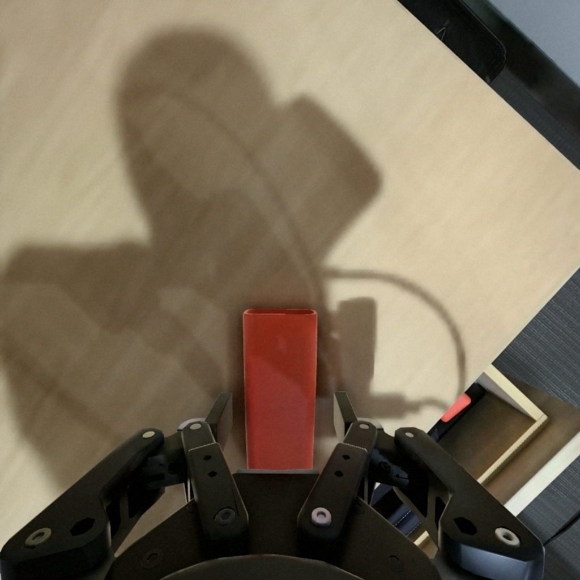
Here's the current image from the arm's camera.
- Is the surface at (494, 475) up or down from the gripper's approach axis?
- Down.
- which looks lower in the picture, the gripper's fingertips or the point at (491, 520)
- The point at (491, 520).
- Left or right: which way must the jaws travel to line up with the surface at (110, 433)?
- Left.
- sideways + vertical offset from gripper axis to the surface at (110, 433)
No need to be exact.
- 11 cm to the left and 2 cm down.
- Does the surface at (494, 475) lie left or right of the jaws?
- Right.
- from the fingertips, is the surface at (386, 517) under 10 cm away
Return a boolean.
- False
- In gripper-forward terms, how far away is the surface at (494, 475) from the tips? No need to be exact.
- 14 cm.
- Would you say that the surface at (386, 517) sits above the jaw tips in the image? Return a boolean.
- False.
